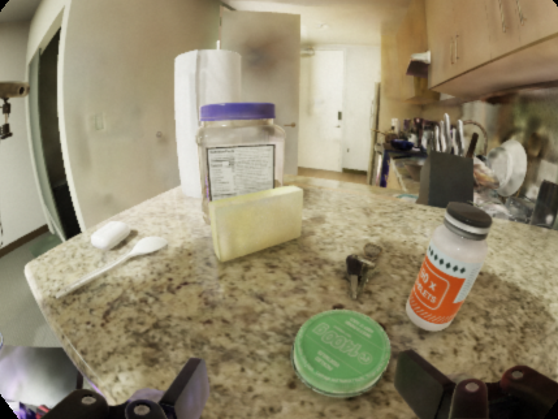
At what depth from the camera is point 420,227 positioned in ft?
1.099

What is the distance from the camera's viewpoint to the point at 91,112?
1.068m

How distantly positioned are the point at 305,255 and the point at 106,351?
0.762ft

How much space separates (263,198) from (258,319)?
0.129m

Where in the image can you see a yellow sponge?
(271, 217)

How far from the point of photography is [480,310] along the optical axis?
0.162 metres

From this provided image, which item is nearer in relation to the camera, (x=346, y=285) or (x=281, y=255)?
(x=346, y=285)

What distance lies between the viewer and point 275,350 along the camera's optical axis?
155mm

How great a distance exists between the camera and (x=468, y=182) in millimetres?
432

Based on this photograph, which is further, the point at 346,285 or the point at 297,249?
the point at 297,249

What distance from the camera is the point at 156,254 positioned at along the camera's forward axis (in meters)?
0.263

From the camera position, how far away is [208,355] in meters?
0.146

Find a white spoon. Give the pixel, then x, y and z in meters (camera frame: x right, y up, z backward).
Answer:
(159, 242), at (-0.154, -0.043, -0.273)

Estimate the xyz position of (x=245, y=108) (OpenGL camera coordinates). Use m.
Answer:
(-0.043, 0.127, -0.275)

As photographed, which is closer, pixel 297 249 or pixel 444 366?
pixel 444 366

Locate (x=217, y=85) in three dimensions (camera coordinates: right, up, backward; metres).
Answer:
(-0.110, 0.220, -0.367)

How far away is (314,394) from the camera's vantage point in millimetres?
120

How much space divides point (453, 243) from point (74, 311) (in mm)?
337

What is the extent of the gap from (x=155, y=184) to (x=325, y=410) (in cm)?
197.4
